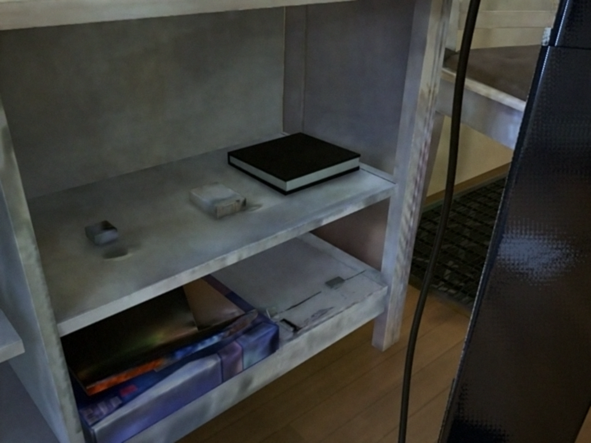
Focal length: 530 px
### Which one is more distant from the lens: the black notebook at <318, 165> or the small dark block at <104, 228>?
the black notebook

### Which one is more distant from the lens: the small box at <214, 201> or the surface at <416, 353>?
the surface at <416, 353>

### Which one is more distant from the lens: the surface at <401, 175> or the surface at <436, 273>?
the surface at <436, 273>

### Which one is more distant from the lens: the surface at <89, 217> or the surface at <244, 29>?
the surface at <244, 29>

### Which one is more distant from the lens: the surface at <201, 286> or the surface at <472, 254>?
the surface at <472, 254>

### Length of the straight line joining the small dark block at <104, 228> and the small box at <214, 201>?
roughly 147 mm

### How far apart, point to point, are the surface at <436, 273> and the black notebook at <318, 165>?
roughly 554 mm

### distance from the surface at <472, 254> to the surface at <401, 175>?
roughly 562 mm

